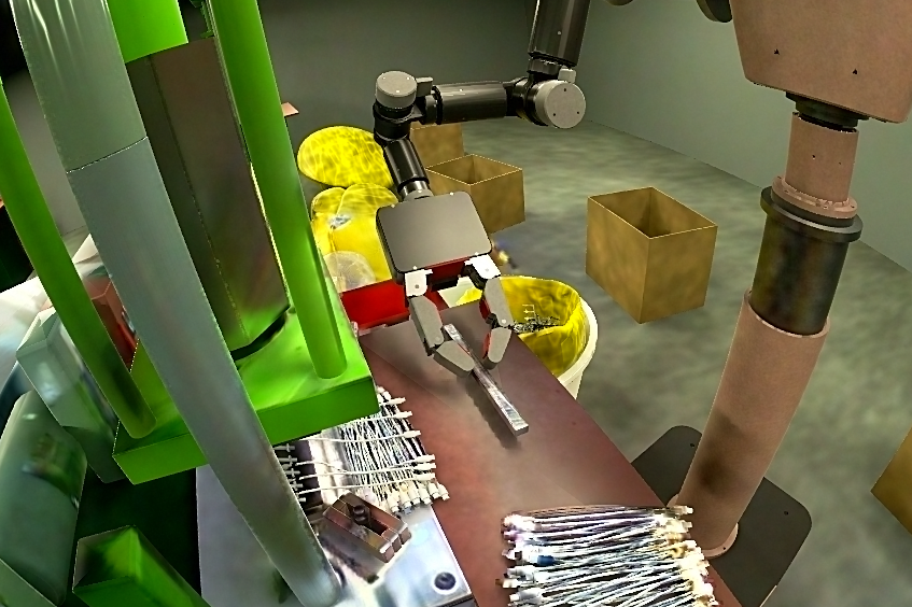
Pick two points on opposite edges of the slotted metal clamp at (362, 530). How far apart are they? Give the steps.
Real span: about 4.7 cm
Edge pixels: (354, 544), (377, 507)
Span in the image = sqrt((377 - 354)^2 + (544 - 507)^2) = 44 px
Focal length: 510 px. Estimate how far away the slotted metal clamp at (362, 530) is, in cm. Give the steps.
Distance = focal length * real span / span in the image = 510 * 4.7 / 44 = 54.5 cm
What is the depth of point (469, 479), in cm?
56.5
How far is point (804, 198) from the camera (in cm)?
48.2
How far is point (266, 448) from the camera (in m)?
0.342
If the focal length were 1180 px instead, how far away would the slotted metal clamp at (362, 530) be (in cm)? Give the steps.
Distance = focal length * real span / span in the image = 1180 * 4.7 / 44 = 126.0 cm
